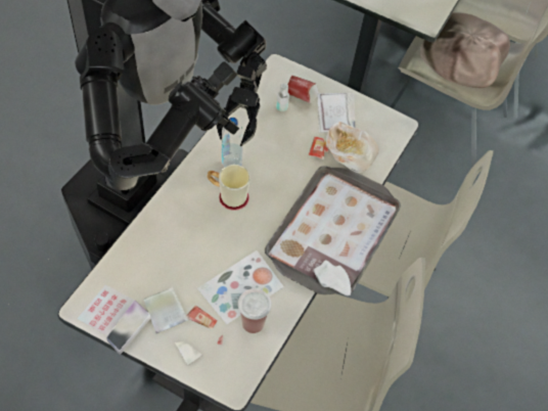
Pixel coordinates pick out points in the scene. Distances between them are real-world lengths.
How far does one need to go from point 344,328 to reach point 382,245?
0.357m

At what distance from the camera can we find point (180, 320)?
211.6 centimetres

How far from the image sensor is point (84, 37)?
216.4cm

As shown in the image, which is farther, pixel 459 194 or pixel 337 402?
pixel 459 194

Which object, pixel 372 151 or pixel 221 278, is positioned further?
pixel 372 151

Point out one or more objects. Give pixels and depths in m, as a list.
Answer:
- white illustrated sheet (245, 277): 2.210 m
- paper food bag (362, 156): 2.457 m
- chair (517, 53): 3.244 m
- white napkin (338, 275): 2.189 m
- printed tray liner (340, 227): 2.325 m
- pink bag (481, 60): 3.047 m

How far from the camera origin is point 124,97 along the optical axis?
2414 mm

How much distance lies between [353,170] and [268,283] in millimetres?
499

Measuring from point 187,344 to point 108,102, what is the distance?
27.18 inches

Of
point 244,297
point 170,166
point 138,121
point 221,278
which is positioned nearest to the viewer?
point 244,297

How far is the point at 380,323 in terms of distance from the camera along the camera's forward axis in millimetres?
2465

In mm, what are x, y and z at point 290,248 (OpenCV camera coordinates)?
(51, 130, 2271)

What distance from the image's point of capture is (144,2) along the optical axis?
6.363ft

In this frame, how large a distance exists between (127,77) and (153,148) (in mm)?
338

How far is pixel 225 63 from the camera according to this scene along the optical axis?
2061 millimetres

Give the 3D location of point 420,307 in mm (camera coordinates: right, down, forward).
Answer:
(404, 280, 2078)

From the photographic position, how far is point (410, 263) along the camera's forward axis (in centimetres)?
265.2

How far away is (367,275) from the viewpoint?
260.2cm
